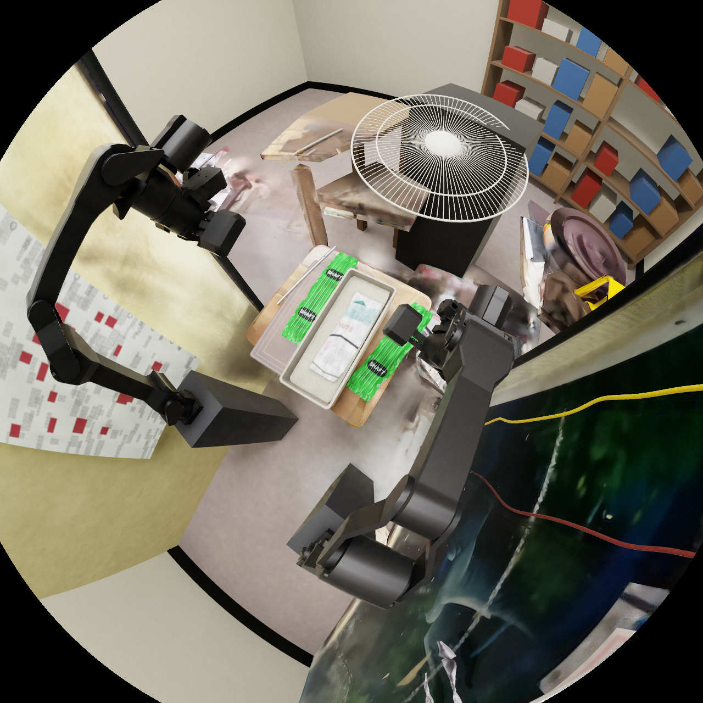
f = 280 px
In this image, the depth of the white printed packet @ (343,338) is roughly 53.2 cm.
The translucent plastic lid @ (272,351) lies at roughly 59.2 cm from the camera.
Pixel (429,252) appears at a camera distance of 122.0 cm.
